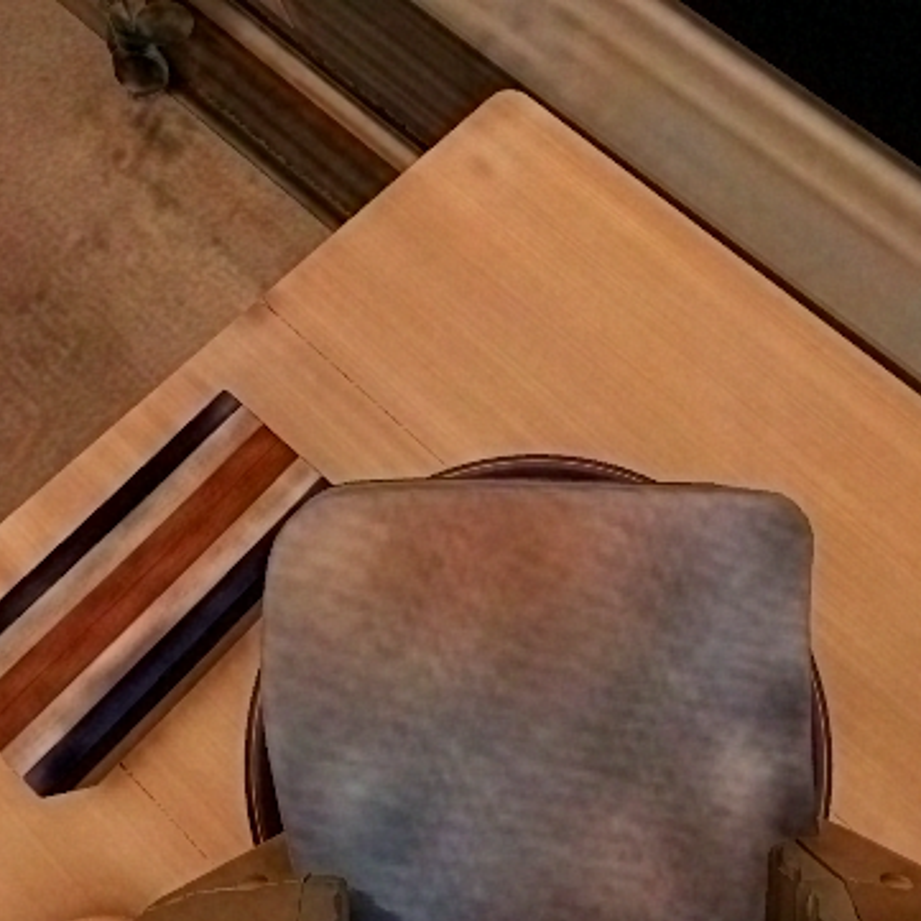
[request] tell me up or down in the wrist image to point at the striped block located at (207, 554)
[reply] up
[request] gripper has to go right for the striped block? Answer yes or no.
[reply] no
[request] If the hand keeps moving straight where it points, how far until the fingertips are level with the striped block, in inches?
[reply] about 4.8 in
